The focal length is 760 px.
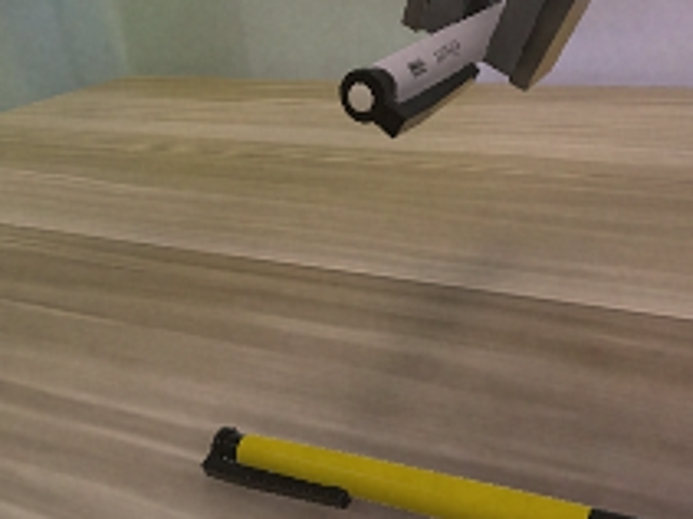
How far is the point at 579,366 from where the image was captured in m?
0.204

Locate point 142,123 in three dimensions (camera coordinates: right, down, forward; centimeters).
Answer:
(-13.2, -8.6, 53.1)

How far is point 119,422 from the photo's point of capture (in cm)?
20.7

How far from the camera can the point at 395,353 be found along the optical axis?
8.77 inches

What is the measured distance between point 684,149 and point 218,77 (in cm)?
40.6

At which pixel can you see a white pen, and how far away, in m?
(441, 60), 0.150 m

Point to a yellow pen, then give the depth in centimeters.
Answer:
[293, 461], 17.0 centimeters

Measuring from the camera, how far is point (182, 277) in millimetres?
291

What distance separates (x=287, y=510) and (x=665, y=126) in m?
0.326

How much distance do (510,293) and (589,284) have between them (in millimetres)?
27

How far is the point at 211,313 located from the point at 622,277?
140 millimetres

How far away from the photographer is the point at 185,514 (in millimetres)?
170

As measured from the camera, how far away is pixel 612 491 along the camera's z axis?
0.517 feet

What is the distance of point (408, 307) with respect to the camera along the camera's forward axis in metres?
0.248

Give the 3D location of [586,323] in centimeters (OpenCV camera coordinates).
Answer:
(7.4, 2.0, 22.5)

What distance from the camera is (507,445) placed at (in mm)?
177
